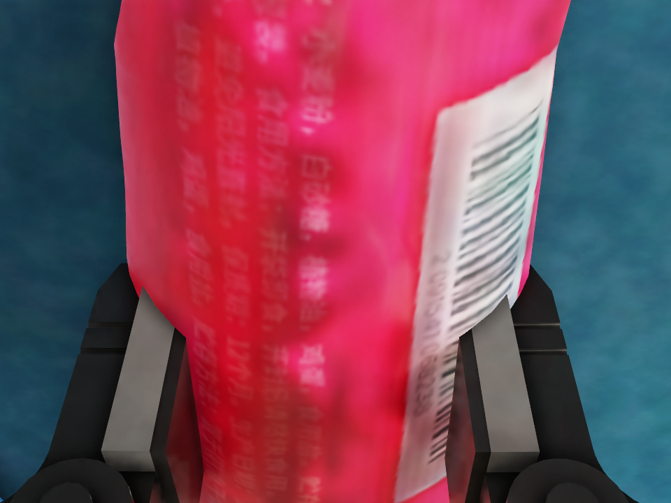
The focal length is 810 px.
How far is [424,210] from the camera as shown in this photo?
0.081 metres

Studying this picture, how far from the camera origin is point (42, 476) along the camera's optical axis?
8.1 cm

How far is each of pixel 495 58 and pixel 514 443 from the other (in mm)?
39

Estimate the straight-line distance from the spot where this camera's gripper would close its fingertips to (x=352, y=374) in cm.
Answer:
2.4

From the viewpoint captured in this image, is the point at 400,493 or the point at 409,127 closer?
the point at 409,127

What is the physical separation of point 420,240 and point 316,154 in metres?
0.015

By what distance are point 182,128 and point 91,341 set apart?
0.034 m

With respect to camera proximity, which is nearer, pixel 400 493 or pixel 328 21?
pixel 328 21

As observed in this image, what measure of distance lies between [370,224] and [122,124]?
0.105 ft

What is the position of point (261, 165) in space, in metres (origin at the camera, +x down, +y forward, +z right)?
(-0.008, 0.077, -0.007)

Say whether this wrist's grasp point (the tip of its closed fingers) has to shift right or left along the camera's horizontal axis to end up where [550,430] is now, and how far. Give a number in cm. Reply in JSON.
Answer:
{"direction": "right", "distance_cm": 2.5}

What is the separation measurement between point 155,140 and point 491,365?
44mm

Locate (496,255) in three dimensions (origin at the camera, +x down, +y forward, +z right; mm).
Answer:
(0, 92, 18)

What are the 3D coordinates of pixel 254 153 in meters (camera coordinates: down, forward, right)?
(-0.009, 0.076, -0.008)

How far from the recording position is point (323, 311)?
3.41 inches

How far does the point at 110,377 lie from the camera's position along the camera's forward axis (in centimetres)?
9.5

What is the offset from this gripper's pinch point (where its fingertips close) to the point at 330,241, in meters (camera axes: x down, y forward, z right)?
(-0.008, -0.033, 0.001)

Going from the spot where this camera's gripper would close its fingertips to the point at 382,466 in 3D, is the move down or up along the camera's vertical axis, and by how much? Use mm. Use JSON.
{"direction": "down", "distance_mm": 20}

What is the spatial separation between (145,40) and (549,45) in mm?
41

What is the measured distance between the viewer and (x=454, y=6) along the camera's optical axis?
0.224ft

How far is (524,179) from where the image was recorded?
0.091 m

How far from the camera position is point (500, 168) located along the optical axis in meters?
0.085

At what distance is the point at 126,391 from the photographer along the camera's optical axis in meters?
0.089

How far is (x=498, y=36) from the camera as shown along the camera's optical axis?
0.074 meters

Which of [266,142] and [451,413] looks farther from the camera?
[451,413]
